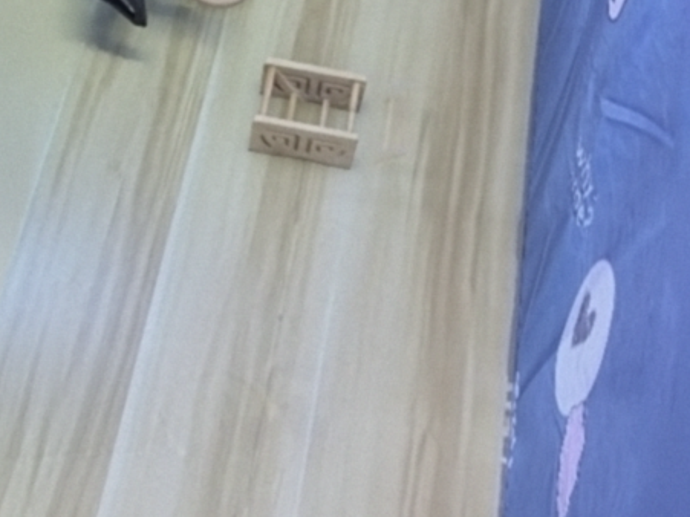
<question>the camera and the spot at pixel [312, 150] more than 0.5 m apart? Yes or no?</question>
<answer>Yes</answer>
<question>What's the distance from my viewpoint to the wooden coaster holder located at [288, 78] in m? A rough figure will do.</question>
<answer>1.3 m</answer>
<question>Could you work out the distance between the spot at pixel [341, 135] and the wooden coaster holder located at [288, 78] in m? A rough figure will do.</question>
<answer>0.1 m</answer>
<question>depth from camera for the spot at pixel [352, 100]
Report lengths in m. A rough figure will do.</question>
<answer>1.3 m</answer>
